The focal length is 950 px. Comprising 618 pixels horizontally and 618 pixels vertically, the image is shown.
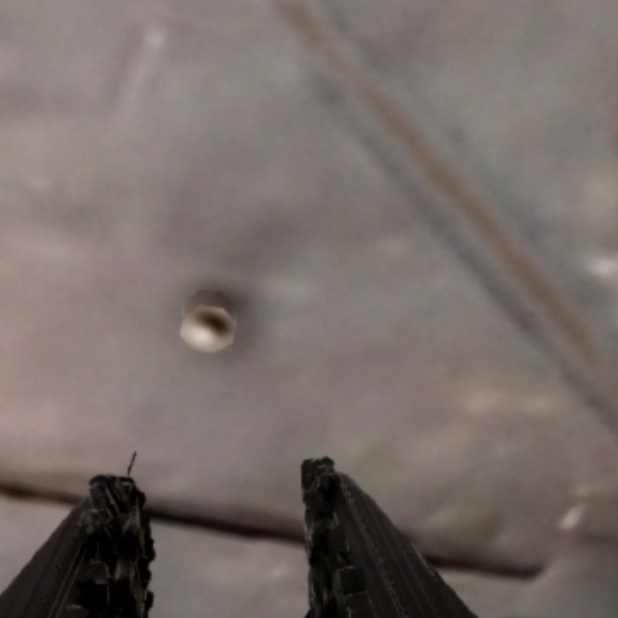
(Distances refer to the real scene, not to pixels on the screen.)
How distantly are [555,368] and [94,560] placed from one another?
3.54 inches

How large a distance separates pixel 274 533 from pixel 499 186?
69 millimetres

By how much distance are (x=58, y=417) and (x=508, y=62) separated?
0.082 m

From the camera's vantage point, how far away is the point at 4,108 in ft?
0.385

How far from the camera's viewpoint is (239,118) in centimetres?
12.1

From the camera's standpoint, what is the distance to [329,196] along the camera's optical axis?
0.421ft

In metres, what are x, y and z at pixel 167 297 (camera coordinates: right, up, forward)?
(-0.020, 0.002, 0.134)

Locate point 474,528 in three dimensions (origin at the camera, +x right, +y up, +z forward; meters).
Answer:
(0.028, -0.037, 0.163)

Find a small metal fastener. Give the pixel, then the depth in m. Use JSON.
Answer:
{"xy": [213, 326], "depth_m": 0.131}

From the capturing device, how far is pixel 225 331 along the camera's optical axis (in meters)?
0.132

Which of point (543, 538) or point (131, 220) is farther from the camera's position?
point (543, 538)

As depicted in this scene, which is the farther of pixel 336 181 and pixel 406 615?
pixel 336 181

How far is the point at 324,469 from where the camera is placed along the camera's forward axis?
3.48 inches

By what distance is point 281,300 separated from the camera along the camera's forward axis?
0.136 m

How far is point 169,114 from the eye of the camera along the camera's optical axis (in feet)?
0.394

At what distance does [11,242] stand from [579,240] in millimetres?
79

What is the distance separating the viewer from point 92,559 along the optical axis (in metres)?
0.077

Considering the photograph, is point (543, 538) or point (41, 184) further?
point (543, 538)
